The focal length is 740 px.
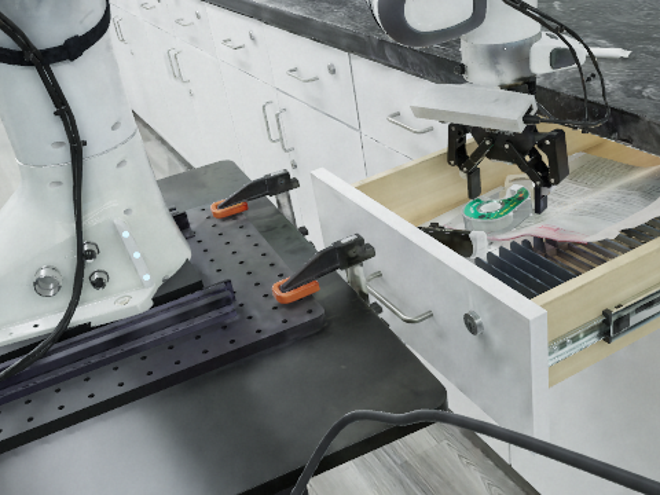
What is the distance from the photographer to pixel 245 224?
0.852 m

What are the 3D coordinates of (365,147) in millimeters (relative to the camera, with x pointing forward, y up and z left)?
(1444, 195, -69)

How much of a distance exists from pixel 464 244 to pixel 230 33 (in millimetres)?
1261

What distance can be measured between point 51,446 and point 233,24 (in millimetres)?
1466

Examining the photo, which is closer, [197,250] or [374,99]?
[197,250]

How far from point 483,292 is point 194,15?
1.737m

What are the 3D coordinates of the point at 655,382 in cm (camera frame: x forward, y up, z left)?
(93.4, -17.2, -41.2)

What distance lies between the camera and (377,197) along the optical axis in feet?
3.092

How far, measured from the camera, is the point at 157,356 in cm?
66.0

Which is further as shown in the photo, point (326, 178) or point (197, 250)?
point (326, 178)

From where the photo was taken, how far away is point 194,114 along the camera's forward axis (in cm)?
257.9

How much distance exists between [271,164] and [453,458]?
2.999 ft

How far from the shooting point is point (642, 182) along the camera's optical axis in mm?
907

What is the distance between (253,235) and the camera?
2.712ft

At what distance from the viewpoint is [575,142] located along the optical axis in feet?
3.512

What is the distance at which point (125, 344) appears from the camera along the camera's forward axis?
2.186 feet

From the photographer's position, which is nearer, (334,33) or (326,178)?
(326,178)
